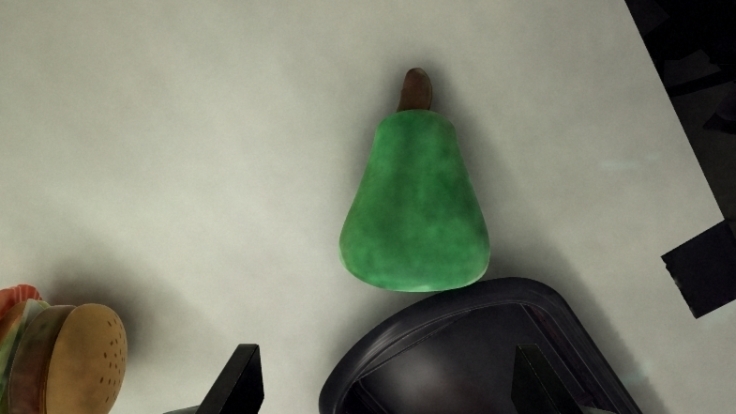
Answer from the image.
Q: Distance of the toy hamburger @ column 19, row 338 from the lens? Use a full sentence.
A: The toy hamburger @ column 19, row 338 lies at roughly 19.0 cm from the camera.
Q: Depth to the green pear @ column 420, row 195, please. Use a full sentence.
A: The green pear @ column 420, row 195 lies at roughly 15.2 cm from the camera.
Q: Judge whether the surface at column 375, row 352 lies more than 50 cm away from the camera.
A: no
